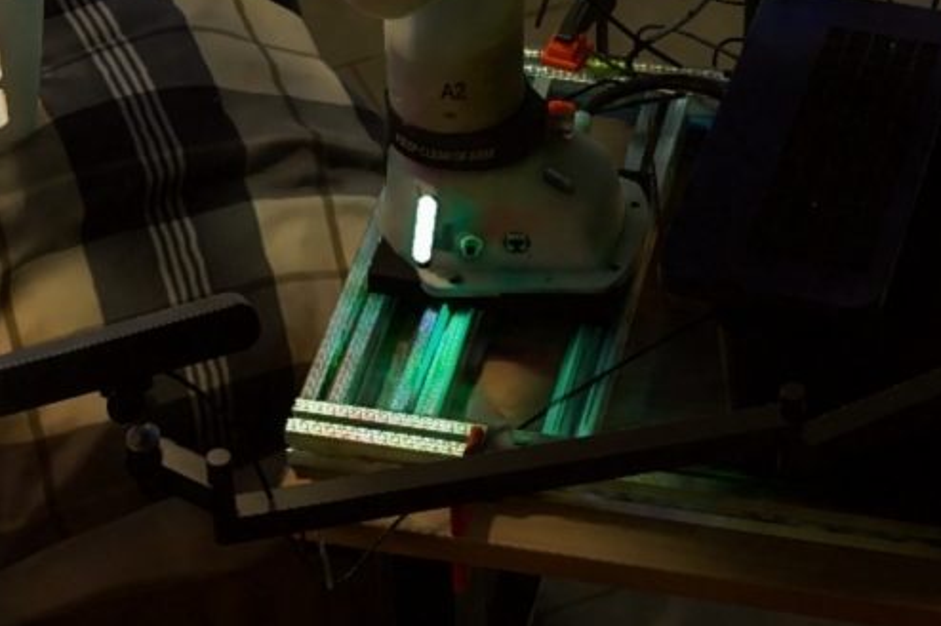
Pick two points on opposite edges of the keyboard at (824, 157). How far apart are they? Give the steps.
True span ~ 17.4 cm
Opposite edges: (712, 122), (919, 188)
Span in pixels = sqrt((919 - 712)**2 + (188 - 122)**2) = 217 px
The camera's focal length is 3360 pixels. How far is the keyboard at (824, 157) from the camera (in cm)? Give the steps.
Distance from the camera = focal length * true span / span in pixels = 3360 * 17.4 / 217 = 269.4 cm
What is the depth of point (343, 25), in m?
4.251
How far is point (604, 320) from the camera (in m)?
2.702
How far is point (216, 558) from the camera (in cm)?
315.8
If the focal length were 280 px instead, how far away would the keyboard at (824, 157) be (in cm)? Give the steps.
Distance from the camera = focal length * true span / span in pixels = 280 * 17.4 / 217 = 22.5 cm
